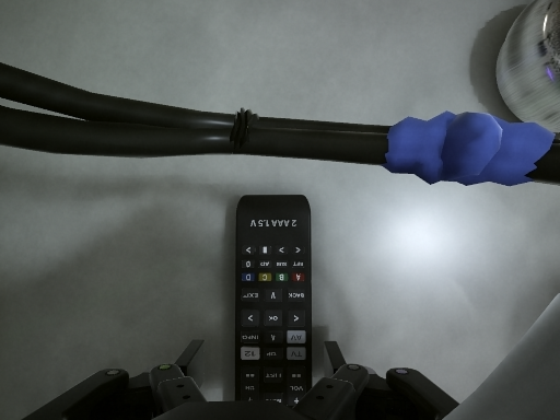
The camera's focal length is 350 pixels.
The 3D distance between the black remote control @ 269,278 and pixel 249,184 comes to 6.0 cm.
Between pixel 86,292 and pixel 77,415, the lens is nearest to pixel 77,415.
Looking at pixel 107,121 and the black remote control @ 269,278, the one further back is the black remote control @ 269,278.
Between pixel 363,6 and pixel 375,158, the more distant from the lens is pixel 363,6.
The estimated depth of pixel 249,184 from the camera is 21.6 cm.
